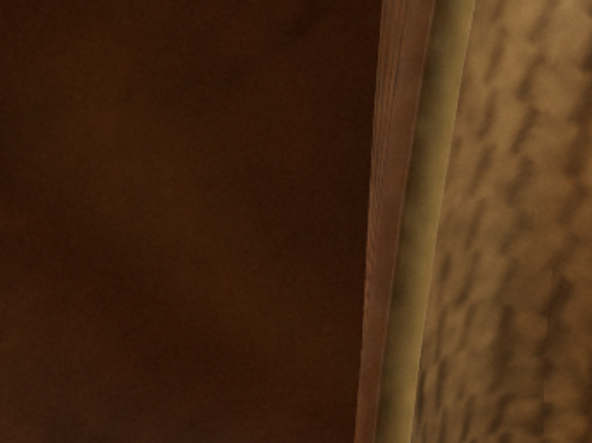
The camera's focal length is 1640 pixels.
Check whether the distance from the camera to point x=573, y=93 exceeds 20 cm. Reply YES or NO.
NO

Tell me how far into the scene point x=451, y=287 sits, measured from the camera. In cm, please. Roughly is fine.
roughly 15 cm

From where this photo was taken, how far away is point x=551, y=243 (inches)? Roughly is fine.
roughly 6 in

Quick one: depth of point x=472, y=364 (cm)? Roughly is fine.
roughly 16 cm

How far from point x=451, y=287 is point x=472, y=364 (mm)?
roughly 10 mm

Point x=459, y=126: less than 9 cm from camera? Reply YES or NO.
NO

